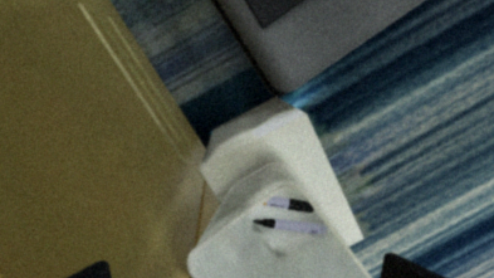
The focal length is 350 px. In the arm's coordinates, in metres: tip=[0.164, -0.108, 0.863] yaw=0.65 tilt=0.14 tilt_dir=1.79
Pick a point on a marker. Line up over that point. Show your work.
Marker: pixel (282, 227)
Going straight down, the gripper lands at: (225, 92)
Offset right in the image ≈ 0.079 m
Offset up in the image ≈ -0.178 m
Image right, in the arm's axes = (cos(yaw), sin(yaw)) = (cos(0.65), sin(0.65)) = (0.796, 0.605)
Image up, in the arm's axes = (-sin(yaw), cos(yaw)) = (-0.605, 0.796)
Move = offset right * image right + offset up * image up = 0.079 * (0.796, 0.605) + (-0.178) * (-0.605, 0.796) = (0.171, -0.094) m
Goal = tip + move = (0.164, -0.108) + (0.171, -0.094) = (0.335, -0.202) m
Distance to move = sqrt(0.171^2 + (-0.094)^2) = 0.195 m
Lined up before moving (within 0.02 m)? 0.195 >= 0.02, so no
